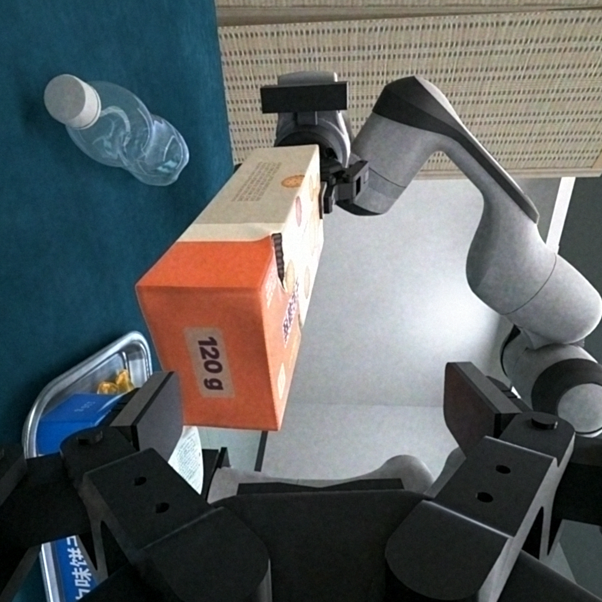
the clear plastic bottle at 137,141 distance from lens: 34.7 cm.
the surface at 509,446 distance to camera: 8.2 cm.
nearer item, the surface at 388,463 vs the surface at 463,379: The surface at 463,379.
